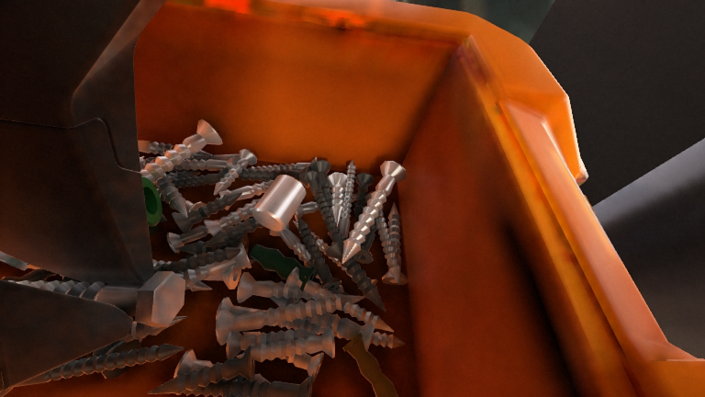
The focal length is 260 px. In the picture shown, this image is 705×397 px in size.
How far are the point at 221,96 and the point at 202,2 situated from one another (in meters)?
0.025

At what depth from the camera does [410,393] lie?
0.066 m

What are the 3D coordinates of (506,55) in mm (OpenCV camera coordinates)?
(37, -34, 61)

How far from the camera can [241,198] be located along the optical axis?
92 mm

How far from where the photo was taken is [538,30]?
22.2 centimetres

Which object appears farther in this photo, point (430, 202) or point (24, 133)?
point (430, 202)

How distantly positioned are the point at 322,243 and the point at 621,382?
6.9 centimetres

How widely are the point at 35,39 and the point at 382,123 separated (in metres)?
0.077

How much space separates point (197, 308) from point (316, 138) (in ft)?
0.216

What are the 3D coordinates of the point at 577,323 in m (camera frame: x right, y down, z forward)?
(0.027, 0.015, 0.030)

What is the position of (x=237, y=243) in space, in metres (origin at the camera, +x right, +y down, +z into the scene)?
(-0.035, 0.014, 0.078)

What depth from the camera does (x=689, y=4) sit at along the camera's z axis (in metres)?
0.155

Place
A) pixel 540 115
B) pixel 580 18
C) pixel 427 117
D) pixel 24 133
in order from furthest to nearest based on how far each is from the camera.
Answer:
pixel 580 18
pixel 427 117
pixel 540 115
pixel 24 133

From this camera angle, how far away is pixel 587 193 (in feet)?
0.807

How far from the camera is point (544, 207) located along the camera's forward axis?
3.8 cm

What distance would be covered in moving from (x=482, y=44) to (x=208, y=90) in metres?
0.082

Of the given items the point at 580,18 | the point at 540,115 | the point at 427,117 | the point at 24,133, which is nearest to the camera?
the point at 24,133

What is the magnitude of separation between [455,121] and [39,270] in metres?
0.117

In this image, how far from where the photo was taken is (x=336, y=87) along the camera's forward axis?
0.080 meters

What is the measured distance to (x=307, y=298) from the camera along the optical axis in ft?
0.238

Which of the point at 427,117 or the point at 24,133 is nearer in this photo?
the point at 24,133

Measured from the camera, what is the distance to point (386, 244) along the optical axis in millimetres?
81
